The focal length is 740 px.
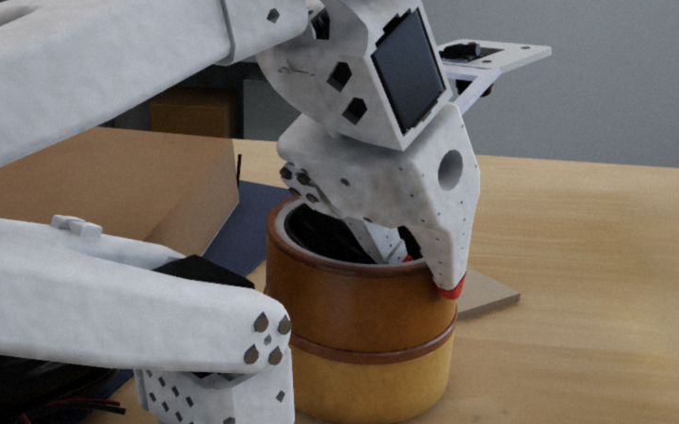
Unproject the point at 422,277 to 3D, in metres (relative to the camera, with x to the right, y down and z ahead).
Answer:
(0.036, 0.028, 0.318)

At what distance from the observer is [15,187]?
450 mm

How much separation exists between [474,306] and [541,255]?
110mm

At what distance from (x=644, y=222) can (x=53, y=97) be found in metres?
0.53

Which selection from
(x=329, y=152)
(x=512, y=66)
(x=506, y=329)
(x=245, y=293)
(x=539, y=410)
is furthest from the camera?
(x=506, y=329)

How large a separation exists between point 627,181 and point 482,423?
0.41 meters

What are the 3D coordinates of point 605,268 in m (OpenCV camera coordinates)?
(0.181, 0.039, 0.510)

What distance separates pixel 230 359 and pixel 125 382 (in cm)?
17.3

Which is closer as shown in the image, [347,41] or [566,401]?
[347,41]

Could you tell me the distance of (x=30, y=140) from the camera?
6.08 inches

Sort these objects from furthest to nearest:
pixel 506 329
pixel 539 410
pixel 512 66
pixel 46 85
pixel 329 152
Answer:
pixel 506 329, pixel 539 410, pixel 512 66, pixel 329 152, pixel 46 85

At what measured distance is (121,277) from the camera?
0.18 metres

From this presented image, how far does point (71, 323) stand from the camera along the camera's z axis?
17.5cm

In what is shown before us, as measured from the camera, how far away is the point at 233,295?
20.9 centimetres

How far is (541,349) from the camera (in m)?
0.41

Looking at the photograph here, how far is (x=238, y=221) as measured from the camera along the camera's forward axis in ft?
1.80

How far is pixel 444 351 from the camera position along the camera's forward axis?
348 mm

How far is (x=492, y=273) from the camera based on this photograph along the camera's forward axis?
0.49m

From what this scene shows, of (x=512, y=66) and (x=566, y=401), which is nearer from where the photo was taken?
(x=512, y=66)

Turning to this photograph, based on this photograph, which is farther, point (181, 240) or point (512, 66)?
point (181, 240)

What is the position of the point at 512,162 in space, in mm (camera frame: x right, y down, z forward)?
(166, -47, 719)

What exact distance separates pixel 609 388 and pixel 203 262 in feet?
0.78

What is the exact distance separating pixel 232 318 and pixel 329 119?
0.274ft
